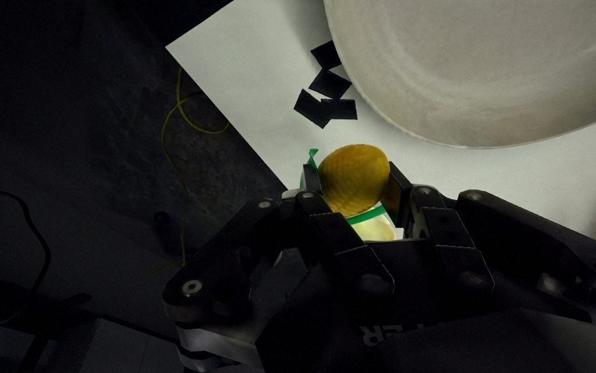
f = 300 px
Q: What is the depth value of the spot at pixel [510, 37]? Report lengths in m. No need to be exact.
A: That's 0.19 m.
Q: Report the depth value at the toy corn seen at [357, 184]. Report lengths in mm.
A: The camera is 149 mm from the toy corn seen at [357, 184].
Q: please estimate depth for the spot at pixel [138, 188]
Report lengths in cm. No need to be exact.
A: 136 cm from the camera.
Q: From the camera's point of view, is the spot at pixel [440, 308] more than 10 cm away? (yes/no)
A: No
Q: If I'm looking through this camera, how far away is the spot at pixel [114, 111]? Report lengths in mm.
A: The depth is 1075 mm.
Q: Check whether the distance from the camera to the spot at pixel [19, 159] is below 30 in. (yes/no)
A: No
